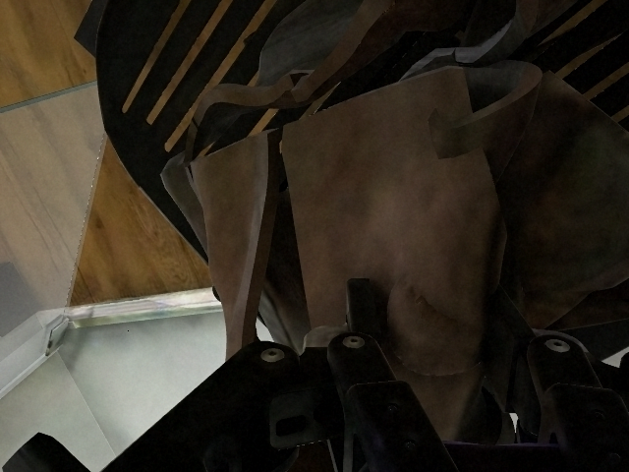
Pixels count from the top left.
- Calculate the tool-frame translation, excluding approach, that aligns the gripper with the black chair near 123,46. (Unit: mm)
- 199 mm to the left; 77 mm up
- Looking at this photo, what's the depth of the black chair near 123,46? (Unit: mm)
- 456 mm
